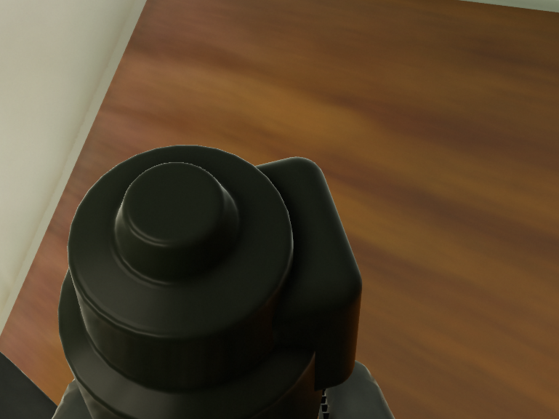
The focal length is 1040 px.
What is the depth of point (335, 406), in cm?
9.1
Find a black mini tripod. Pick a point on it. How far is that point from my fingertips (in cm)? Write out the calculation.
Where the fingertips would meet: pixel (219, 404), depth ≈ 10.3 cm
Black mini tripod: pixel (255, 334), depth ≈ 6.5 cm
Forward = object depth − fingertip depth = 6.5 − 10.3 = -3.8 cm
Right of the fingertips ≈ 0.3 cm
Down from the fingertips ≈ -1.5 cm
Total distance = √(forward² + right² + down²) = √((-3.8)² + 0.3² + (-1.5)²) = 4.1 cm
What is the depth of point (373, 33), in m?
0.440
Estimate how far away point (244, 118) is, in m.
0.483
